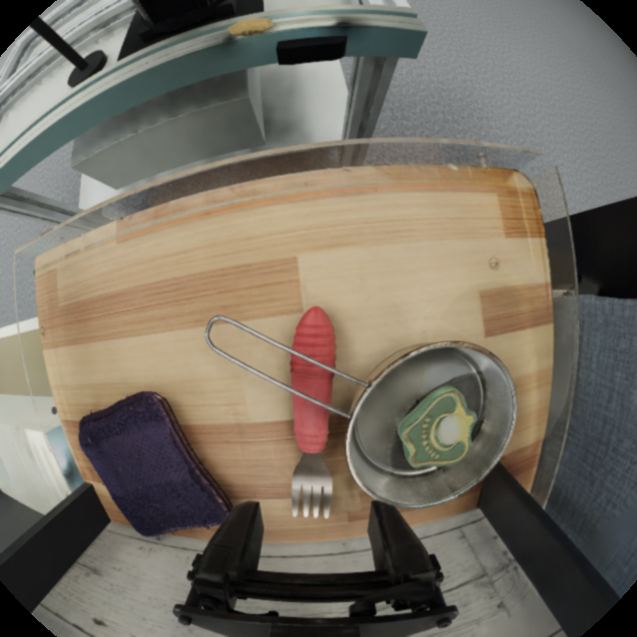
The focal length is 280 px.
Which is at a greater distance from the camera, the dark purple cloth at pixel 146,453 or point 392,581?
[a] the dark purple cloth at pixel 146,453
[b] point 392,581
[a]
distance the metal pan at pixel 367,455 and the dark purple cloth at pixel 146,453
[a] 14.0 centimeters
[b] 19.9 centimeters
[a]
Figure out the depth difference between point 584,175 and the closer point 475,359
[a] 15.7 centimeters
[b] 47.5 centimeters
[c] 82.6 centimeters
[d] 27.3 centimeters
[b]
Next: point 405,406 or point 217,539, which is closer to the camera?
[a] point 405,406
[b] point 217,539
[b]
Find the depth of the metal pan at pixel 367,455.
[a] 8.4 centimeters
[b] 15.4 centimeters
[b]
